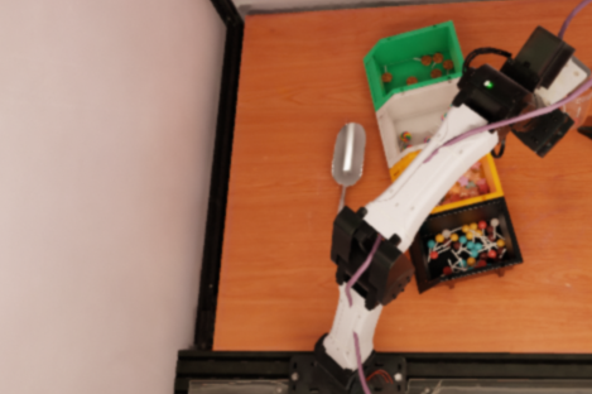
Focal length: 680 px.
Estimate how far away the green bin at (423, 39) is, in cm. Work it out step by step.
Physical size ~ 18.6 cm
Opposite edges: (367, 78), (460, 51)
Size in pixels = sqrt((460 - 367)**2 + (78 - 51)**2) = 97 px
Distance = focal length * physical size / size in pixels = 680 * 18.6 / 97 = 130.4 cm
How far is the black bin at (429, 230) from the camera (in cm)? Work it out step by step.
Physical size ~ 12.7 cm
Opposite edges: (454, 208), (471, 279)
Size in pixels = sqrt((471 - 454)**2 + (279 - 208)**2) = 73 px
Distance = focal length * physical size / size in pixels = 680 * 12.7 / 73 = 118.3 cm
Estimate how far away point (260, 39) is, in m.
1.41
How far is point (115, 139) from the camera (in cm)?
102.4
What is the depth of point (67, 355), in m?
0.89
